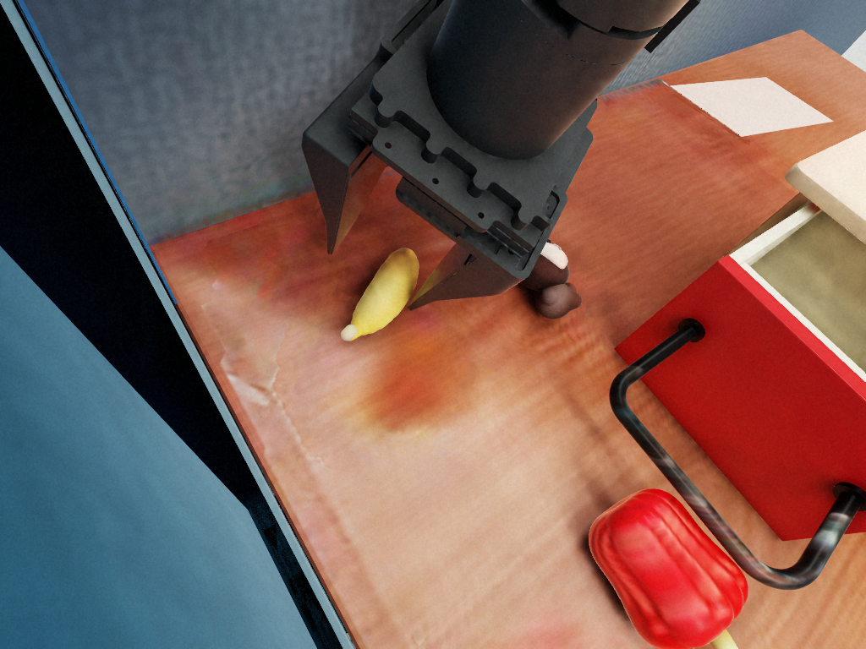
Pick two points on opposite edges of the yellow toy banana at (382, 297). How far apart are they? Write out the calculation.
Real span ≈ 2.2 cm
Opposite edges: (367, 288), (401, 309)
Span in the image = sqrt((401 - 367)^2 + (309 - 288)^2) = 40 px
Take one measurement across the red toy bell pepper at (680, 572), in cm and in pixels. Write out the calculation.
Real span ≈ 4.6 cm
Opposite edges: (624, 606), (721, 549)
Span in the image = sqrt((721 - 624)^2 + (606 - 549)^2) = 113 px
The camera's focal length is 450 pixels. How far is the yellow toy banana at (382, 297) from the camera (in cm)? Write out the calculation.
Distance from the camera = focal length * real span / span in the image = 450 * 2.2 / 40 = 24.8 cm
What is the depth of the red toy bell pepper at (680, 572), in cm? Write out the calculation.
Distance from the camera = focal length * real span / span in the image = 450 * 4.6 / 113 = 18.3 cm
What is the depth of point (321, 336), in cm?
23.7
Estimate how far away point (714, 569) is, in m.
0.176
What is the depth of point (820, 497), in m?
0.204
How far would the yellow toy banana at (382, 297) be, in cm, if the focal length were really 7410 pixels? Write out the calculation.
Distance from the camera = focal length * real span / span in the image = 7410 * 2.2 / 40 = 407.6 cm
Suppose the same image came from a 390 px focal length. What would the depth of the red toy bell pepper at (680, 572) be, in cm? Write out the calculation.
Distance from the camera = focal length * real span / span in the image = 390 * 4.6 / 113 = 15.9 cm
